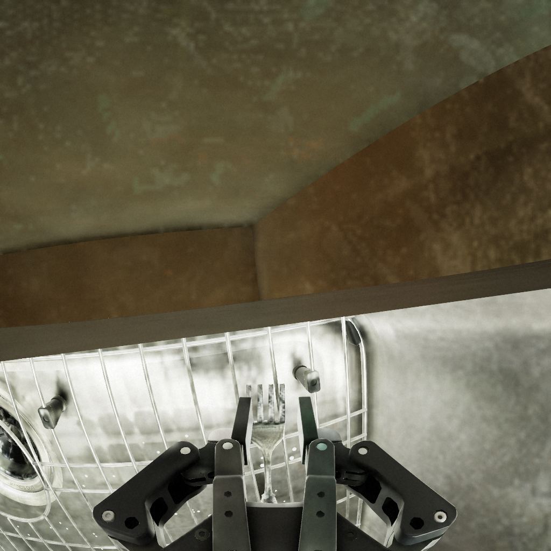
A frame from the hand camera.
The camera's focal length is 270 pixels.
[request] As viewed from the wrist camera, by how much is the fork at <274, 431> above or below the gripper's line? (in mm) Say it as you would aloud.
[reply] down: thirty-one millimetres
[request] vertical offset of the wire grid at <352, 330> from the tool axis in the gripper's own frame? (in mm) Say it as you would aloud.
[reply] up: thirty-one millimetres
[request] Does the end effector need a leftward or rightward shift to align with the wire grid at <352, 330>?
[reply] right
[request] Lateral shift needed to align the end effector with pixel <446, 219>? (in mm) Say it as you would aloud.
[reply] right: one hundred forty-five millimetres
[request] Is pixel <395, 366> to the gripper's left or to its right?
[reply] right
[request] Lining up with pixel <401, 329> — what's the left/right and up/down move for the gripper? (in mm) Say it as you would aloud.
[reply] right: eighty-three millimetres, up: forty-three millimetres
